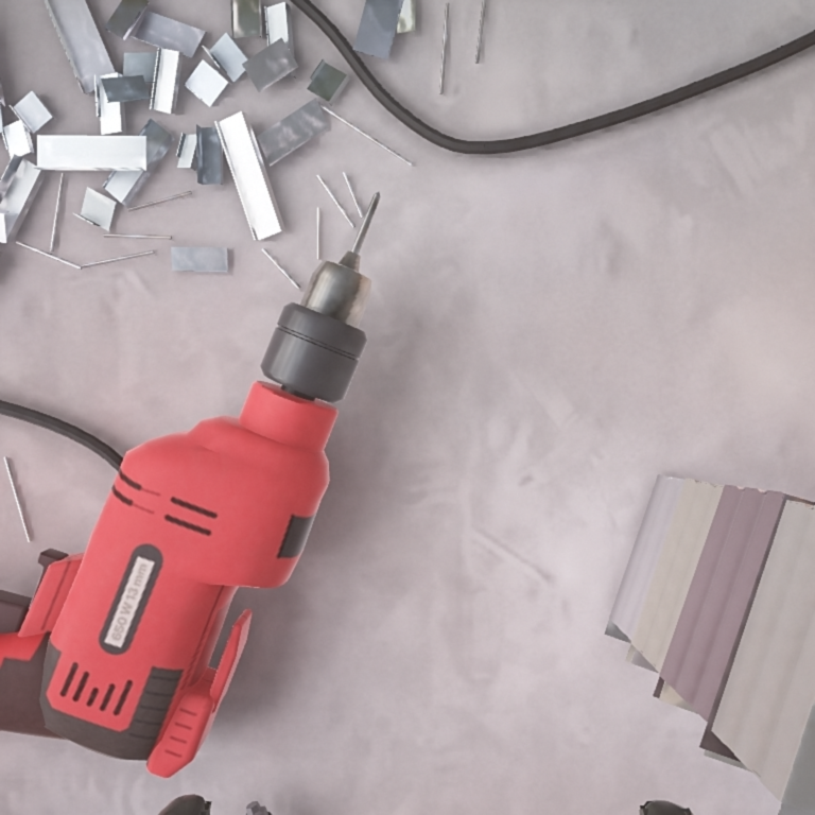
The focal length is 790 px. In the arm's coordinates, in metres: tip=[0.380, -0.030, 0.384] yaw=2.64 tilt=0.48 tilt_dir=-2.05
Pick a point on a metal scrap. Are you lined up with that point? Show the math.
Metal scrap: pixel (48, 151)
Where the gripper would land: (424, 525)
Error right in the picture: about -0.187 m
Error up in the picture: about 0.181 m
Picture right, in the arm's axes = (cos(yaw), sin(yaw)) = (cos(2.64), sin(2.64)) = (-0.877, 0.481)
Picture up, in the arm's axes = (-sin(yaw), cos(yaw)) = (-0.481, -0.877)
Move = error right * picture right + error up * picture up = -0.187 * (-0.877, 0.481) + 0.181 * (-0.481, -0.877) = (0.077, -0.249) m
Goal = tip + move = (0.380, -0.030) + (0.077, -0.249) = (0.457, -0.279) m
Length of the move = sqrt(0.077^2 + (-0.249)^2) = 0.261 m
Lined up (within 0.02 m)? 0.261 >= 0.02, so no
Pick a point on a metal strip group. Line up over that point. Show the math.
Metal strip group: pixel (759, 510)
Where the gripper would land: (424, 525)
Error right in the picture: about 0.108 m
Error up in the picture: about 0.022 m
Picture right, in the arm's axes = (cos(yaw), sin(yaw)) = (cos(2.64), sin(2.64)) = (-0.877, 0.481)
Picture up, in the arm's axes = (-sin(yaw), cos(yaw)) = (-0.481, -0.877)
Move = error right * picture right + error up * picture up = 0.108 * (-0.877, 0.481) + 0.022 * (-0.481, -0.877) = (-0.105, 0.033) m
Goal = tip + move = (0.380, -0.030) + (-0.105, 0.033) = (0.275, 0.003) m
Length of the move = sqrt((-0.105)^2 + 0.033^2) = 0.110 m
Lined up before moving (within 0.02 m)? 0.110 >= 0.02, so no
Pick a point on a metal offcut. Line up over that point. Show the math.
Metal offcut: pixel (252, 192)
Where the gripper would land: (424, 525)
Error right in the picture: about -0.087 m
Error up in the picture: about 0.162 m
Picture right, in the arm's axes = (cos(yaw), sin(yaw)) = (cos(2.64), sin(2.64)) = (-0.877, 0.481)
Picture up, in the arm's axes = (-sin(yaw), cos(yaw)) = (-0.481, -0.877)
Move = error right * picture right + error up * picture up = -0.087 * (-0.877, 0.481) + 0.162 * (-0.481, -0.877) = (-0.002, -0.184) m
Goal = tip + move = (0.380, -0.030) + (-0.002, -0.184) = (0.378, -0.214) m
Length of the move = sqrt((-0.002)^2 + (-0.184)^2) = 0.184 m
Lined up before moving (within 0.02 m)? 0.184 >= 0.02, so no
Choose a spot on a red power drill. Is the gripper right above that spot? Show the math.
Red power drill: pixel (186, 501)
Where the gripper would land: (424, 525)
Error right in the picture: about -0.097 m
Error up in the picture: about 0.016 m
Picture right, in the arm's axes = (cos(yaw), sin(yaw)) = (cos(2.64), sin(2.64)) = (-0.877, 0.481)
Picture up, in the arm's axes = (-sin(yaw), cos(yaw)) = (-0.481, -0.877)
Move = error right * picture right + error up * picture up = -0.097 * (-0.877, 0.481) + 0.016 * (-0.481, -0.877) = (0.077, -0.061) m
Goal = tip + move = (0.380, -0.030) + (0.077, -0.061) = (0.457, -0.091) m
Length of the move = sqrt(0.077^2 + (-0.061)^2) = 0.098 m
Lined up (within 0.02 m)? 0.098 >= 0.02, so no
